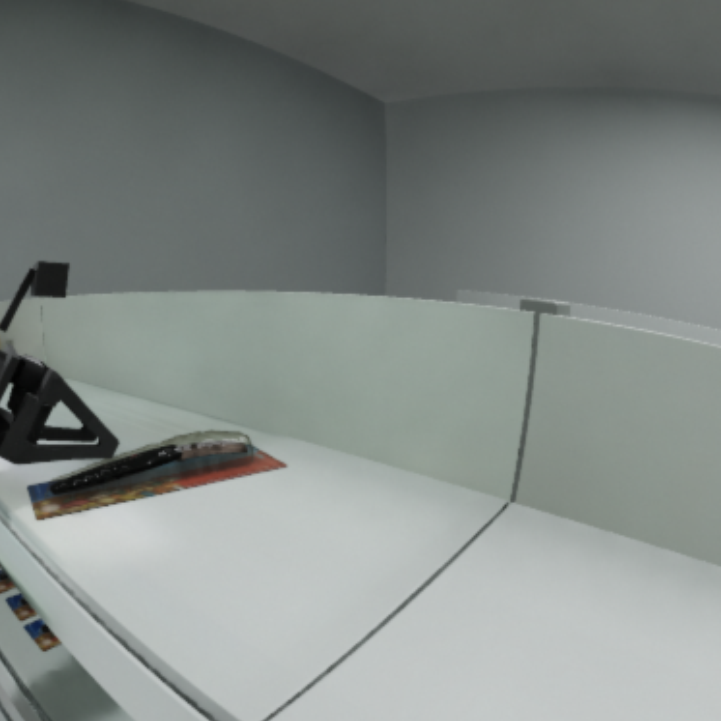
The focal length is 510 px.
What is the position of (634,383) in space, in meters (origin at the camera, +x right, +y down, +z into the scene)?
(0.200, 0.008, 0.340)

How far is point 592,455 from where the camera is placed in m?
0.362

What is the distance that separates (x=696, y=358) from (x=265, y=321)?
1.320 feet

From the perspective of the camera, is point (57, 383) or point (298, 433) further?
point (298, 433)

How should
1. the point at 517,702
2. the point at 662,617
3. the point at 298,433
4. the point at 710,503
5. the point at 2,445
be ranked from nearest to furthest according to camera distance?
the point at 517,702
the point at 662,617
the point at 2,445
the point at 710,503
the point at 298,433

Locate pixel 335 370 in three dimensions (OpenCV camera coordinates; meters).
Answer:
(-0.024, 0.009, 0.490)

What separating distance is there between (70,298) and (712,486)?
90.9 cm

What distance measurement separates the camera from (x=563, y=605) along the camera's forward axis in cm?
25.4

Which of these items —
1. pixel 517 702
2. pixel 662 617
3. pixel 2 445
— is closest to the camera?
pixel 517 702

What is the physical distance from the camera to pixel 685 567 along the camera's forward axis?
0.977ft

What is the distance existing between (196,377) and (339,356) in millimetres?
221

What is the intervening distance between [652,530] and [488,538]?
0.448 ft

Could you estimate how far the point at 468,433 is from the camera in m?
0.420

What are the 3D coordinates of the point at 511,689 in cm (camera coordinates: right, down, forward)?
(7.4, 13.9, 18.8)

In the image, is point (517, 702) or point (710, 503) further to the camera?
point (710, 503)

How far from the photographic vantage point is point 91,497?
0.346 m

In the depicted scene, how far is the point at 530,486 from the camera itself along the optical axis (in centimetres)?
39.2

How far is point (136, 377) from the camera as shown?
2.261ft

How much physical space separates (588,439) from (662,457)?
0.194 ft

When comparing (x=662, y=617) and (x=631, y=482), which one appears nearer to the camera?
(x=662, y=617)

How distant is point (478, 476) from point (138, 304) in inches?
19.90

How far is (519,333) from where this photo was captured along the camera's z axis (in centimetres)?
38.8

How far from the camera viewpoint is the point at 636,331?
13.24 inches
